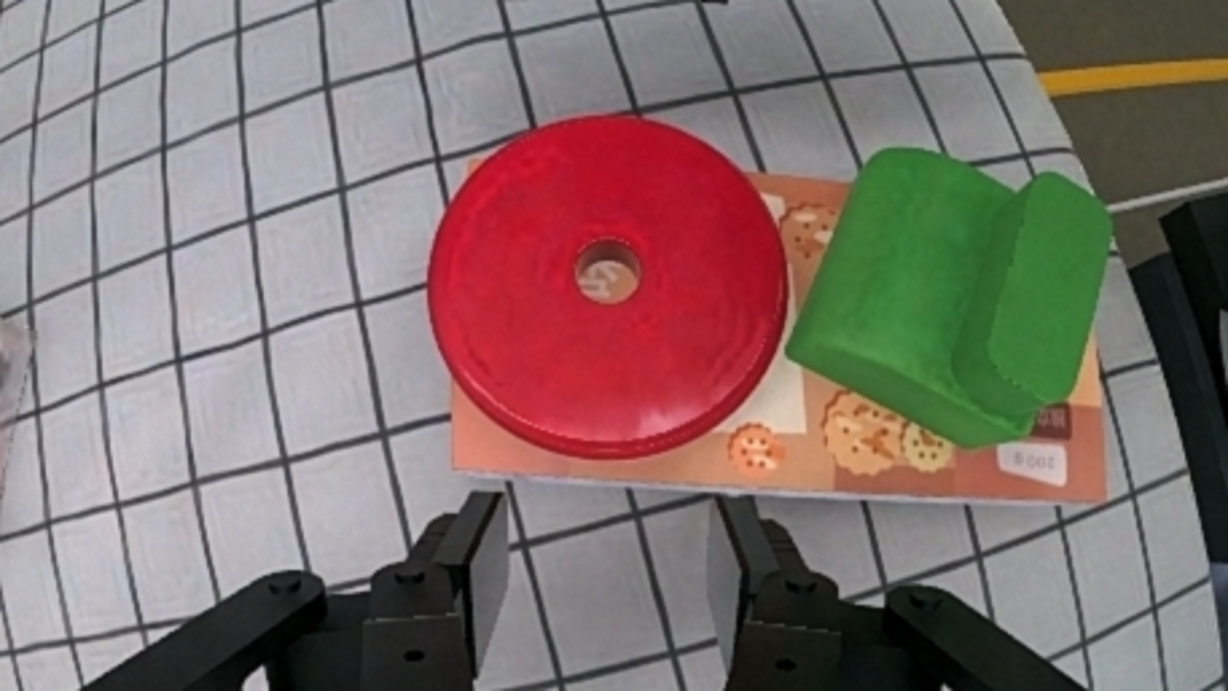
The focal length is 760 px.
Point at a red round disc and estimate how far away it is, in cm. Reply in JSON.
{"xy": [533, 208], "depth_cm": 19.9}
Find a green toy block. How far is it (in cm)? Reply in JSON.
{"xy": [931, 340], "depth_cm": 17.5}
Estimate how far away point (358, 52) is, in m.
0.275
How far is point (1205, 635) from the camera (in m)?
0.237
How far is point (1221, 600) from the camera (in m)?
0.380
